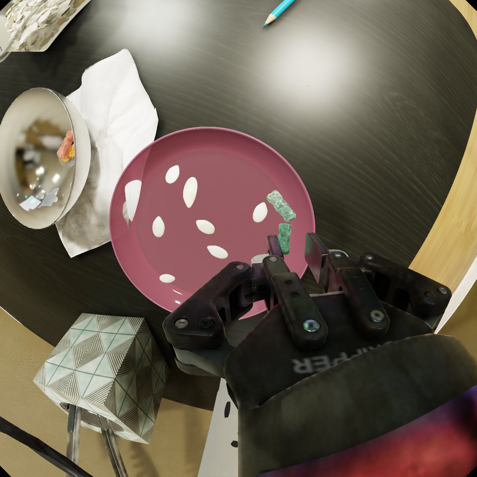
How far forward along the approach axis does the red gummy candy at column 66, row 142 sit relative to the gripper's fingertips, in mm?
Around 24 mm forward.
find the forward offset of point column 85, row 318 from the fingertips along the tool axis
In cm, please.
About 3.3 cm, forward only.
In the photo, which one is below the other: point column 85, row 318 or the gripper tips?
In the photo, point column 85, row 318 is below the gripper tips.
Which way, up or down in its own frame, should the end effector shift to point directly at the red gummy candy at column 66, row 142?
Go up.
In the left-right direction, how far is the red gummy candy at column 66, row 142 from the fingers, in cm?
Close to 20.1 cm left.
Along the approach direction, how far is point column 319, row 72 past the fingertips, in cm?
Still 4.3 cm.
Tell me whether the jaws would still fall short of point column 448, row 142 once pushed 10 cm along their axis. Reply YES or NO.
NO
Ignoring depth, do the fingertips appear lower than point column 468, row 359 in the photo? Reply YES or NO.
NO.
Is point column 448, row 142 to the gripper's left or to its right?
Point column 448, row 142? right.
